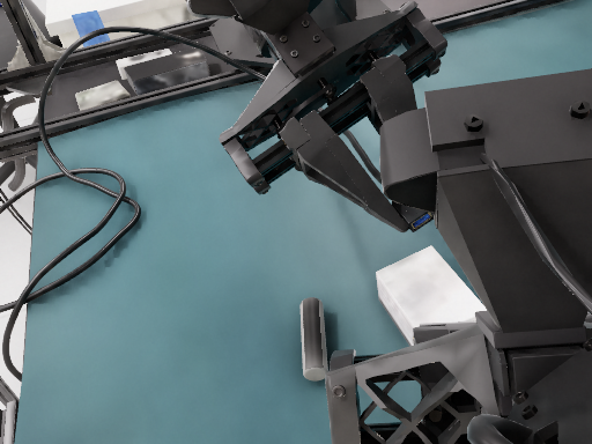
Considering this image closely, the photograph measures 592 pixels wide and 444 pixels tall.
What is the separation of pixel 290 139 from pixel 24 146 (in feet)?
1.339

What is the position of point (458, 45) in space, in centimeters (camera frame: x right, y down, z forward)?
(18.5, -20.1, 68.5)

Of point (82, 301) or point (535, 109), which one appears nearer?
point (535, 109)

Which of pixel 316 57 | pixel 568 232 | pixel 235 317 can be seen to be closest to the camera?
pixel 568 232

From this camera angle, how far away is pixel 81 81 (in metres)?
0.755

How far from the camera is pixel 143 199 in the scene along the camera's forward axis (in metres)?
0.555

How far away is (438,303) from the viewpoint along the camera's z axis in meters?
0.377

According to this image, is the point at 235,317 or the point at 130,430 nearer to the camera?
the point at 130,430

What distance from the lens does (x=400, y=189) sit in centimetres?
18.5

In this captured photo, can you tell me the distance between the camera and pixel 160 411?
0.385 metres

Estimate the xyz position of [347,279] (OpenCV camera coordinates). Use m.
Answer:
(0.038, 0.043, 0.448)

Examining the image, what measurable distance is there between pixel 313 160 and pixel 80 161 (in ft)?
1.142

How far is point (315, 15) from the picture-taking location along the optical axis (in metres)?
0.640

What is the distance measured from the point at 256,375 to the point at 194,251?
0.446 ft

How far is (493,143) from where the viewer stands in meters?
0.174

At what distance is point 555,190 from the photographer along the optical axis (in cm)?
17.0

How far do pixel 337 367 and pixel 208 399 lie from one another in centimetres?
16.9
